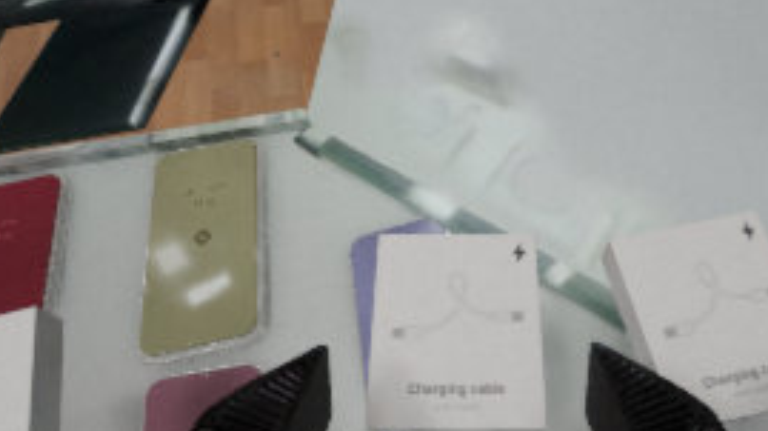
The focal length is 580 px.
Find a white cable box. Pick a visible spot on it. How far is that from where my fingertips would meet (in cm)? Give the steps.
Where the fingertips would meet: at (458, 359), depth: about 20.9 cm
White cable box: at (443, 301), depth: about 23.8 cm
Forward = object depth - fingertip depth = 23.8 - 20.9 = 2.9 cm
Right of the fingertips: about -0.6 cm
Down from the fingertips: about -1.6 cm
Straight-line distance = sqrt(forward^2 + right^2 + down^2) = sqrt(2.9^2 + (-0.6)^2 + (-1.6)^2) = 3.4 cm
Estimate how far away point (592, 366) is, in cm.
18.7
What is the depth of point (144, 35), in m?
0.300
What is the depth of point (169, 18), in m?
0.305
